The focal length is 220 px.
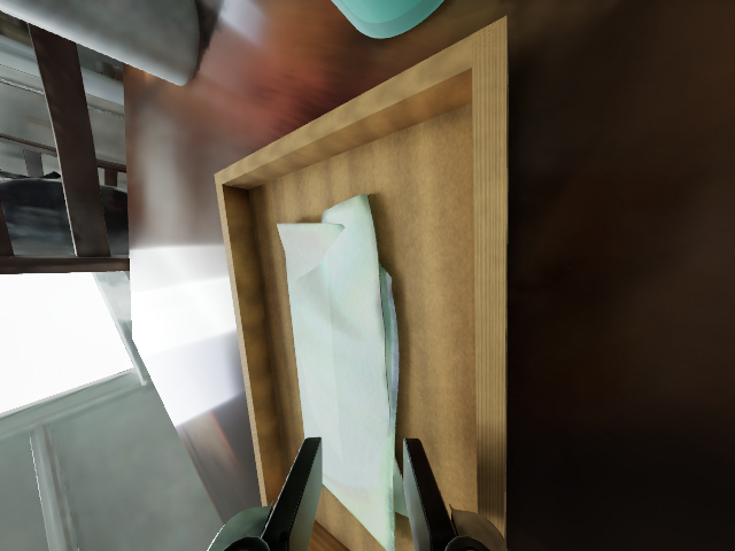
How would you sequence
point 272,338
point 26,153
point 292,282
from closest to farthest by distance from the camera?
point 292,282
point 272,338
point 26,153

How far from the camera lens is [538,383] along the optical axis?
0.083 metres

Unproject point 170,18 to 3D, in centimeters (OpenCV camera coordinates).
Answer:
(-14.1, -18.3, 15.7)

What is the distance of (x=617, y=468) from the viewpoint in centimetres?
7.4

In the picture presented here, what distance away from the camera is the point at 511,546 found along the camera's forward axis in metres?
0.096

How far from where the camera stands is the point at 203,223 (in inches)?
8.46

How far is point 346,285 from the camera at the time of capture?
110mm

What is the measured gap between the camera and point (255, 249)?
157 millimetres

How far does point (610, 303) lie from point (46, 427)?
1.284m

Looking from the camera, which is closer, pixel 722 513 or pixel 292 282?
pixel 722 513

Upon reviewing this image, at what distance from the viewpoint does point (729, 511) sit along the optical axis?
0.062 m

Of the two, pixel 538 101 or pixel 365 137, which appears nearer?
pixel 538 101

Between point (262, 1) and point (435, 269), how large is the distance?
191 millimetres

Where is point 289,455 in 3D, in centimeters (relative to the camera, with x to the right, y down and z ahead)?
(-6.0, 14.0, 17.1)

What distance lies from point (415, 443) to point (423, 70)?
0.414 ft

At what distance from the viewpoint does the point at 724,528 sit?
0.063m

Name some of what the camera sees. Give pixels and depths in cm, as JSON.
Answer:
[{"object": "wooden tray", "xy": [428, 77], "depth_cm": 6.6}, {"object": "white napkin", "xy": [330, 257], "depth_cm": 11.4}, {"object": "chair", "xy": [85, 240], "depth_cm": 37.8}]
